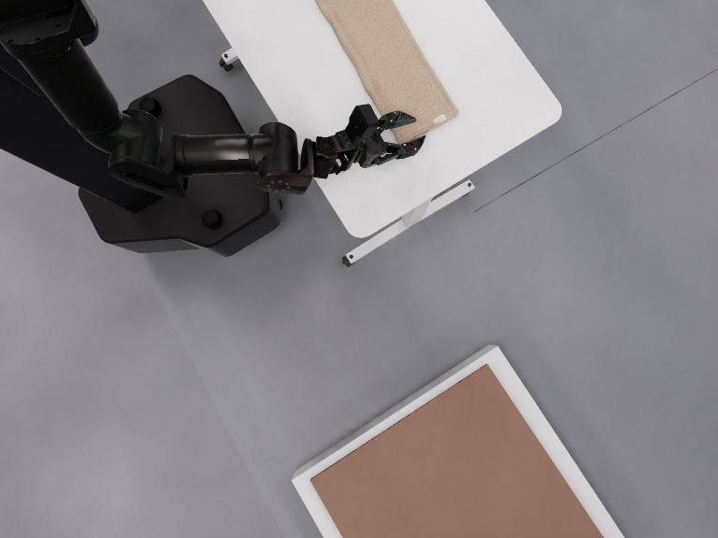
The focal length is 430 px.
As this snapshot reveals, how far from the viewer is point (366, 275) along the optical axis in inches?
69.64

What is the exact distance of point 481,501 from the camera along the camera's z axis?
1.52 m

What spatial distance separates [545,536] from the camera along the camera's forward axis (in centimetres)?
149.9

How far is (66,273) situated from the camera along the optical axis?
1782 mm

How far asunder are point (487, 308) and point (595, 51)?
4.043 feet

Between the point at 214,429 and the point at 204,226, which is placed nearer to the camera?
the point at 204,226

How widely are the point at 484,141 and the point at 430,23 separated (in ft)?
1.07

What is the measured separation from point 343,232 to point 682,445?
1560 mm

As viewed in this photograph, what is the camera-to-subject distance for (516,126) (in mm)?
1024

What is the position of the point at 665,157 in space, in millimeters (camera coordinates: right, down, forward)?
(1291, -471, 1824)

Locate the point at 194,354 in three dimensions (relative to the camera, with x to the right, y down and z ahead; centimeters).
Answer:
(-65.8, 34.3, 173.3)

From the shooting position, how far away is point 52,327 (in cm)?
175.3

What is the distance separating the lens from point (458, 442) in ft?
5.07

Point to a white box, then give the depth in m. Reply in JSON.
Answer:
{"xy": [337, 452], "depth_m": 1.562}

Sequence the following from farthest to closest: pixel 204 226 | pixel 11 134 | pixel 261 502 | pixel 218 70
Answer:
pixel 218 70 > pixel 261 502 > pixel 204 226 > pixel 11 134

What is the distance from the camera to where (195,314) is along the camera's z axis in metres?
1.75

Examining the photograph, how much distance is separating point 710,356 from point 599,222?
2.209ft

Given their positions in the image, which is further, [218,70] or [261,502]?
[218,70]
